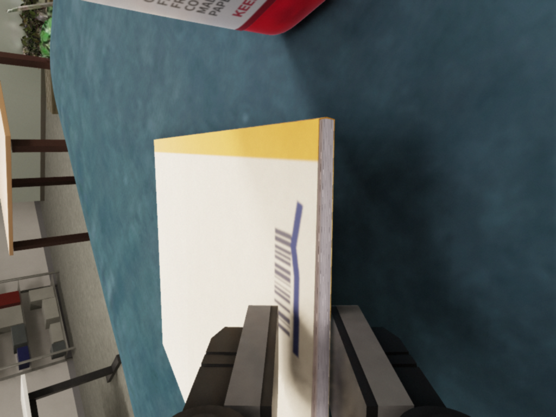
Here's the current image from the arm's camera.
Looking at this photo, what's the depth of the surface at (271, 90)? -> 16.0 centimetres
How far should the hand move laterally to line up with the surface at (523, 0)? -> 4.9 centimetres right
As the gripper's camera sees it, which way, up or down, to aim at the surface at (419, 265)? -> up
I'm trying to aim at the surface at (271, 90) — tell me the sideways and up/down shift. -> 0.8 centimetres left; 6.8 centimetres up
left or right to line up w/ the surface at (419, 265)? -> right
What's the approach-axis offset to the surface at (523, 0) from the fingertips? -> 1.5 centimetres
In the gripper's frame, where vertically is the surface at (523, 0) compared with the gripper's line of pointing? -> 7.8 centimetres up
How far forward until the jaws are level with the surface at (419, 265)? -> 3.2 centimetres
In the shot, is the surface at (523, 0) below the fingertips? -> no
